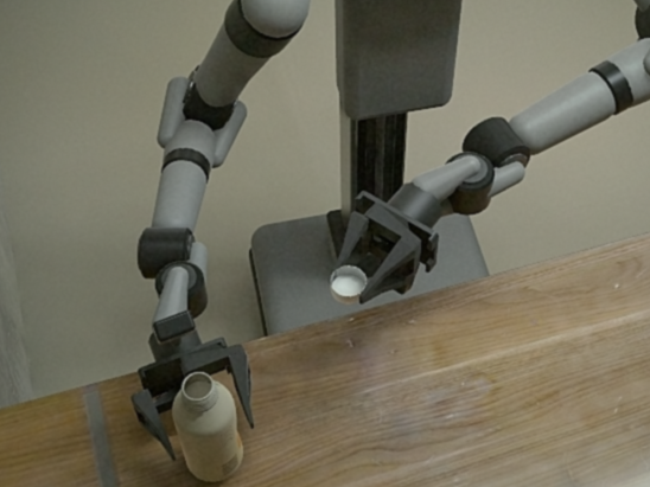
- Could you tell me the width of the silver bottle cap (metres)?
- From the image, the width of the silver bottle cap is estimated at 0.038 meters.
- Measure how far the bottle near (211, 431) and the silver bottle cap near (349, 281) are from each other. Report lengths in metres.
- The silver bottle cap near (349, 281) lies at a distance from the bottle near (211, 431) of about 0.214 meters.
